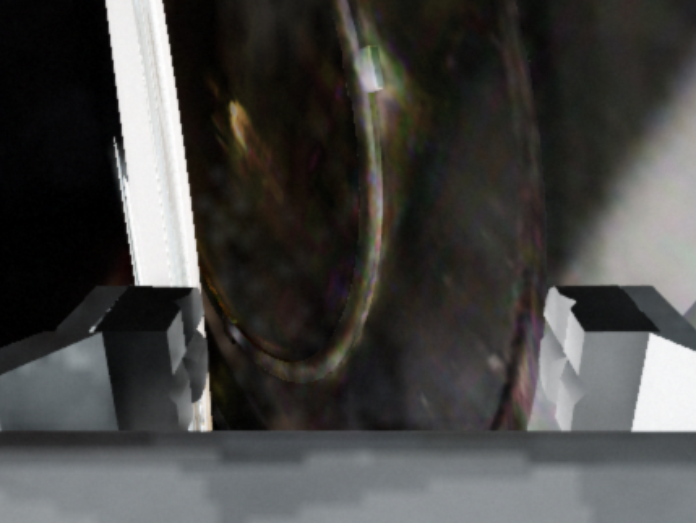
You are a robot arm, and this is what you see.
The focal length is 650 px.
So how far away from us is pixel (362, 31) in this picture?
Roughly 21.7 centimetres from the viewpoint.
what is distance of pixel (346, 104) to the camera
23.7 centimetres, roughly.
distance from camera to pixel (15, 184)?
That's 51.6 centimetres.
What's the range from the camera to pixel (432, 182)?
Its depth is about 20.5 centimetres.
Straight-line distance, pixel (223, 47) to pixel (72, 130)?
My estimate is 24.5 centimetres.
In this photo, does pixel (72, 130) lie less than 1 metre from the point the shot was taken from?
yep
